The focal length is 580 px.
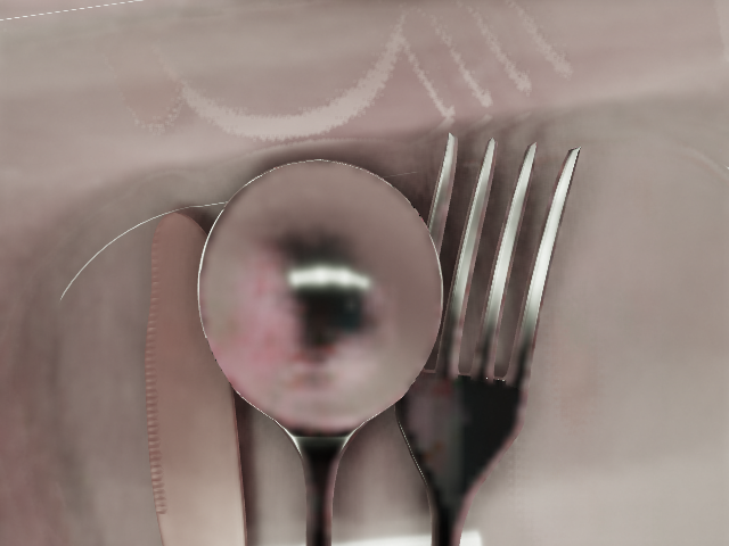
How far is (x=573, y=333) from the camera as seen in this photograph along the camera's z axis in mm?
101

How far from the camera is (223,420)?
0.096 metres

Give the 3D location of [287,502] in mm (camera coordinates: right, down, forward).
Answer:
(-14, 41, 105)

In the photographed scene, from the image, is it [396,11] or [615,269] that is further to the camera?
[615,269]

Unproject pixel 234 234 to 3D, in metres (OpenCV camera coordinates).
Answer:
(-0.019, -0.006, 0.084)

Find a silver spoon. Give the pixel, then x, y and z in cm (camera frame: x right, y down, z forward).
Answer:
[319, 300], at (-0.7, 0.5, 9.6)

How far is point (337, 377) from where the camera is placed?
9.5 centimetres

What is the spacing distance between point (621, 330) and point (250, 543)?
77mm

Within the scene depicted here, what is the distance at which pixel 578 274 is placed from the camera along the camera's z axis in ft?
0.324

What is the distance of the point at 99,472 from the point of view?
10.1 cm

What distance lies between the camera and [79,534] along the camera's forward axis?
0.335ft

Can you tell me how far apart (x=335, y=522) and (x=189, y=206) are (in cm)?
6.2

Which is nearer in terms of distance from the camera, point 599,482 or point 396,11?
point 396,11

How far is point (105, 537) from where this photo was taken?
104mm

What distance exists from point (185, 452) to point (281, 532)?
0.024 meters

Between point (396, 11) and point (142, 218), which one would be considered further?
point (142, 218)

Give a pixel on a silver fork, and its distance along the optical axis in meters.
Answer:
[460, 439], 0.101 meters

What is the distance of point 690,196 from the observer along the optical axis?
9.7 centimetres
